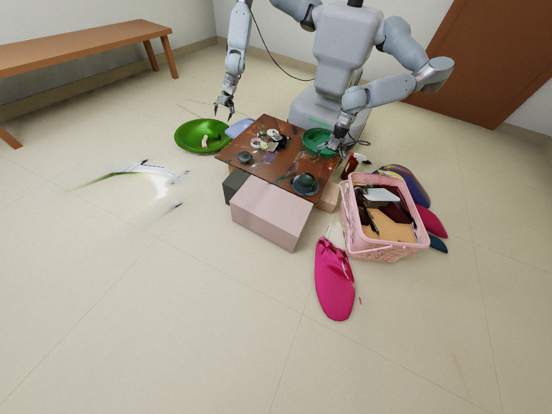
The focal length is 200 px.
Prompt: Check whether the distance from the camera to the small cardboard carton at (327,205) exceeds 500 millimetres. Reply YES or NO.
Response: YES

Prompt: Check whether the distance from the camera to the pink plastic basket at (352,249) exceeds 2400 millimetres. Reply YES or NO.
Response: NO

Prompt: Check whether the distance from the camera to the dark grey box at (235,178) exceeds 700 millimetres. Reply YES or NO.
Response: YES

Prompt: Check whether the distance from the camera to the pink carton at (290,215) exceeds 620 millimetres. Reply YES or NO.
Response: YES

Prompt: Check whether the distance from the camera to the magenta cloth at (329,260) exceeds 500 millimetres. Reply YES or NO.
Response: YES

